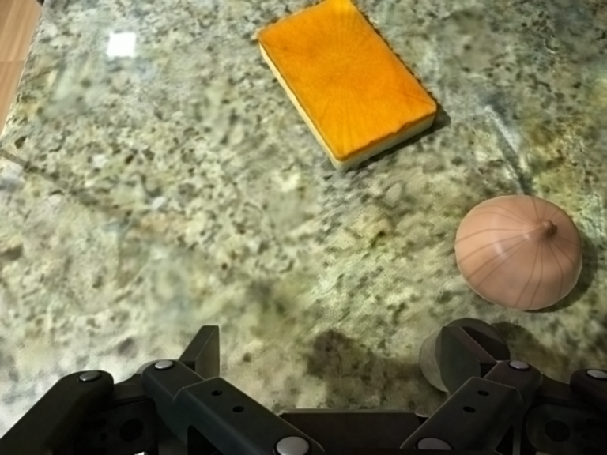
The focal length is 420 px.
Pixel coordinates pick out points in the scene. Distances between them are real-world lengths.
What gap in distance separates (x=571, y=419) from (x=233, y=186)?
202 millimetres

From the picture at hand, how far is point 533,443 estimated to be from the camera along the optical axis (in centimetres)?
11.3

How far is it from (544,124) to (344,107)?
0.411 feet

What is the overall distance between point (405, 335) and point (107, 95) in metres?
0.254

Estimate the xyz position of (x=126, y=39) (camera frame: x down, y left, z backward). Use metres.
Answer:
(-0.142, 0.133, -0.313)

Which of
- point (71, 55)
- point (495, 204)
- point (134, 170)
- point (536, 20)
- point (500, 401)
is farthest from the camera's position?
point (71, 55)

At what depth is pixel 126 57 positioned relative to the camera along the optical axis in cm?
30.6

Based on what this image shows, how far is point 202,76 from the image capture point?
11.56 inches

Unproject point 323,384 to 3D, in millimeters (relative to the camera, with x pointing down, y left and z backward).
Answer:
(79, -10, -211)

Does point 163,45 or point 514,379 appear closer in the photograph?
point 514,379

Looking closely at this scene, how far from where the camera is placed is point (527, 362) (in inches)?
8.17

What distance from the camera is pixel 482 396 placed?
0.093 m

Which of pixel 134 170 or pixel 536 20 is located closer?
pixel 134 170

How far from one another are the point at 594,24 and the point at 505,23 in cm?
5.9

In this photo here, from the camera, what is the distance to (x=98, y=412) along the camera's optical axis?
4.20 inches

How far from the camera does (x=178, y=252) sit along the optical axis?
24.4cm

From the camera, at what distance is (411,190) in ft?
0.813
